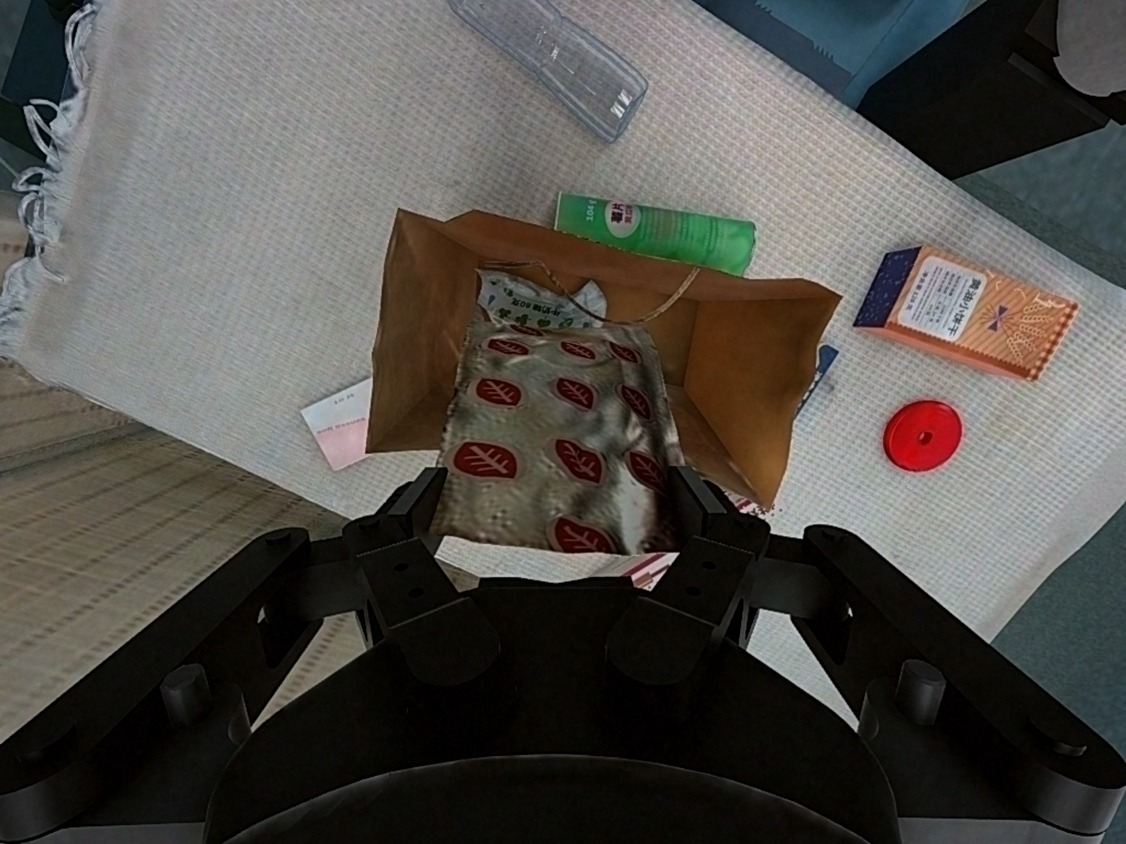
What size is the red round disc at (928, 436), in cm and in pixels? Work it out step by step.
Actual span: about 9.6 cm
Endpoints: (883, 436), (962, 436)
Span in pixels = 962 - 883 = 79 px
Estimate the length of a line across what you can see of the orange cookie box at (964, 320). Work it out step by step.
Actual span: about 10.8 cm
Endpoints: (949, 360), (984, 268)
Span in pixels = sqrt((984 - 949)^2 + (360 - 268)^2) = 98 px
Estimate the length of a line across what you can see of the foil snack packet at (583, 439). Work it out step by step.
Actual span: about 9.3 cm
Endpoints: (442, 434), (679, 443)
Span in pixels = sqrt((679 - 442)^2 + (443 - 434)^2) = 237 px
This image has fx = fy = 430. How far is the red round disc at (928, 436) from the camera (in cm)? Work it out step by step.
Depth = focal length * actual span / span in pixels = 430 * 9.6 / 79 = 52.3 cm
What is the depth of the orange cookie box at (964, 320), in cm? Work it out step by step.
Depth = focal length * actual span / span in pixels = 430 * 10.8 / 98 = 47.4 cm
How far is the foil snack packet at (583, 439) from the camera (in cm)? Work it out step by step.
Depth = focal length * actual span / span in pixels = 430 * 9.3 / 237 = 16.9 cm
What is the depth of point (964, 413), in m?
0.559
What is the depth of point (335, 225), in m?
0.500
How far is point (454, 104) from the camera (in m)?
0.471
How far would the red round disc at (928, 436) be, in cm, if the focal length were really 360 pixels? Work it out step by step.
Depth = focal length * actual span / span in pixels = 360 * 9.6 / 79 = 43.7 cm
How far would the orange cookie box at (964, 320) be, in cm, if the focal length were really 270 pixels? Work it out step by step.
Depth = focal length * actual span / span in pixels = 270 * 10.8 / 98 = 29.8 cm
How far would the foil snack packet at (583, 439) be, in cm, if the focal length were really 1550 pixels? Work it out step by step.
Depth = focal length * actual span / span in pixels = 1550 * 9.3 / 237 = 60.8 cm
